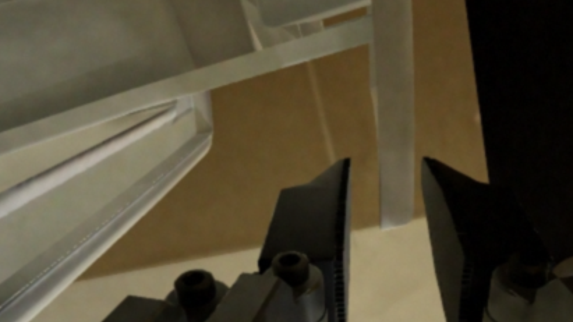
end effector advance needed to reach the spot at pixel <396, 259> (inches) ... 10
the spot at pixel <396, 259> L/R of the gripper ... right
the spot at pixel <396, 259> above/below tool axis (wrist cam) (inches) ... down: 8
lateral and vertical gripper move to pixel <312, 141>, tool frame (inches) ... left: 2, down: 4
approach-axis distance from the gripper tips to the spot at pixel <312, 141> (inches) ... 11
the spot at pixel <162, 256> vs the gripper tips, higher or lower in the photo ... lower
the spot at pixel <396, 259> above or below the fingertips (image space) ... below
